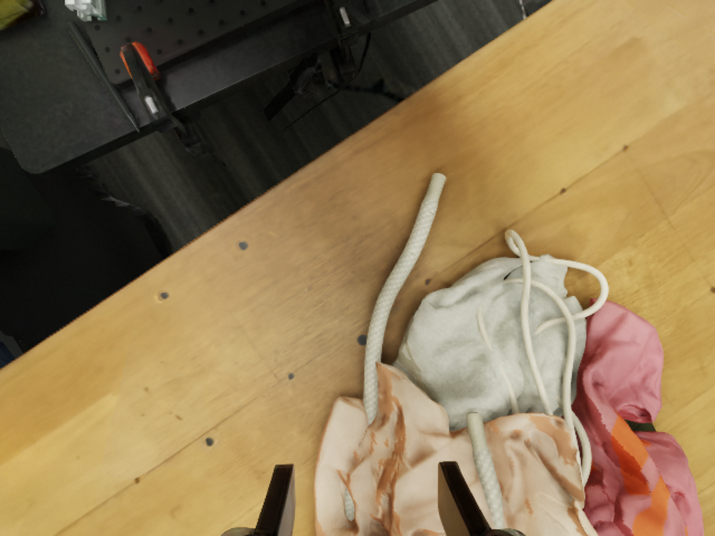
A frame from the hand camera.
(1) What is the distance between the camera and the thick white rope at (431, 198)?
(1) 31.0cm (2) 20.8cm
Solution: (1)
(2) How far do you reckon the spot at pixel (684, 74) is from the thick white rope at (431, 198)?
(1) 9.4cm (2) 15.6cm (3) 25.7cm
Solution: (3)
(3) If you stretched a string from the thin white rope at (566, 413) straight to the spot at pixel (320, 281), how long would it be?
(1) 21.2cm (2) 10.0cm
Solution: (1)
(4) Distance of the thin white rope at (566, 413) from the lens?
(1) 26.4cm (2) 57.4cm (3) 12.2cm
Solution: (1)
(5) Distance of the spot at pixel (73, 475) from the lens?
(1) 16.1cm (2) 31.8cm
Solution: (2)
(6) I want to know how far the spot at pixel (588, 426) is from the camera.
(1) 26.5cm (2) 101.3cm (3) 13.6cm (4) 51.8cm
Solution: (1)
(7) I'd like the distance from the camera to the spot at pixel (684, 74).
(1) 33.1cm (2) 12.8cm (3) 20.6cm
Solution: (1)
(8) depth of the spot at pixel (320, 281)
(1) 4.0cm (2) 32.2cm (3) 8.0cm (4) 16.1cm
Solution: (2)
